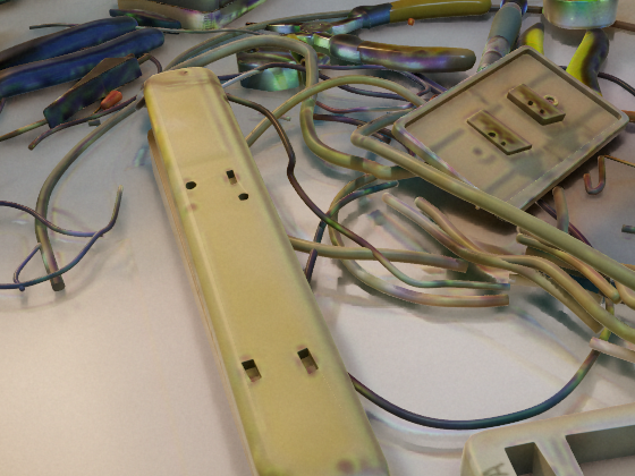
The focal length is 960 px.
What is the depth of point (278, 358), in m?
0.300
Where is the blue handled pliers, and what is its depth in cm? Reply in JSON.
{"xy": [50, 61], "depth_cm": 57.0}
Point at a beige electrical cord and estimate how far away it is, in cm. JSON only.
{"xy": [77, 152], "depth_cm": 49.9}
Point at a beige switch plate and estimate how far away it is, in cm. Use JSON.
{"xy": [558, 118], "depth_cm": 47.2}
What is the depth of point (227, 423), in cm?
34.0
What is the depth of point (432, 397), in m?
0.346
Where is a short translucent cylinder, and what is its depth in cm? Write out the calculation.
Pixel: (566, 7)
Edges: (543, 2), (618, 2)
Span in pixels = 618 − 543 = 75 px
True span ≈ 4.7 cm
Depth = focal length × true span ÷ span in pixels = 960 × 4.7 ÷ 75 = 60.2 cm
